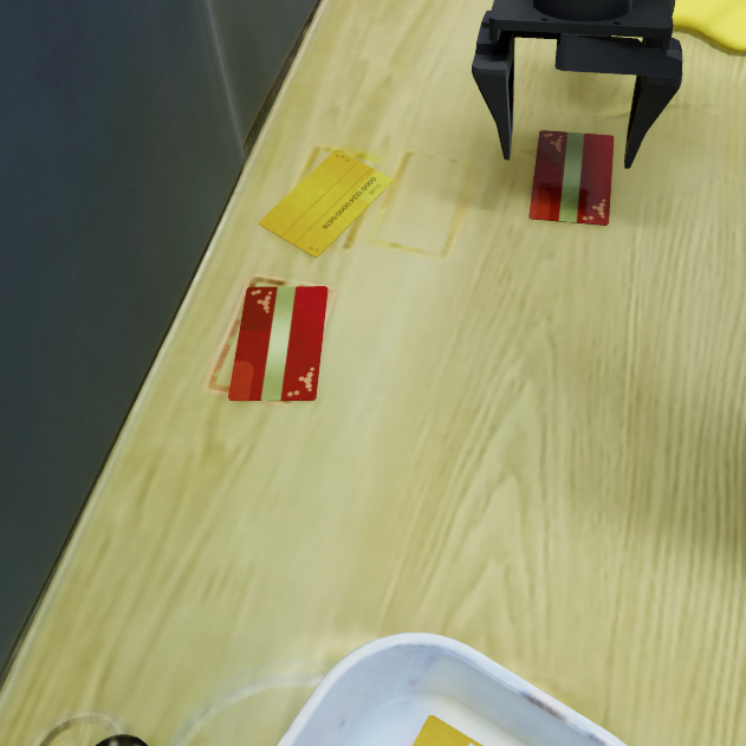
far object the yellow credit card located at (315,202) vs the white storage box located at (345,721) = the yellow credit card
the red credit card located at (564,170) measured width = 5.4 cm
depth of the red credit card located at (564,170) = 69.1 cm
